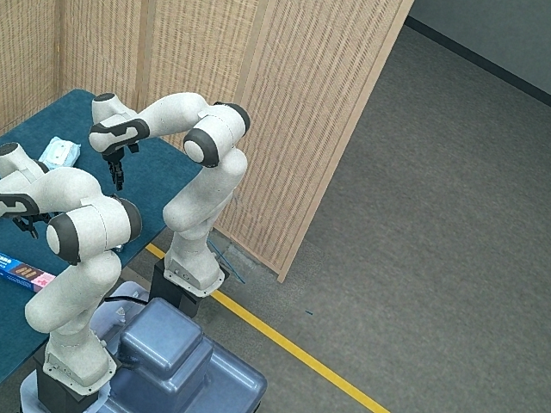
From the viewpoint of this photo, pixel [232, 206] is 3.2 metres away.
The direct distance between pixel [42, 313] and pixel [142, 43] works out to 1.6 metres.
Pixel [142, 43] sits 2.9 metres from the camera.
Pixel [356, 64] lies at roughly 2.3 metres from the camera.
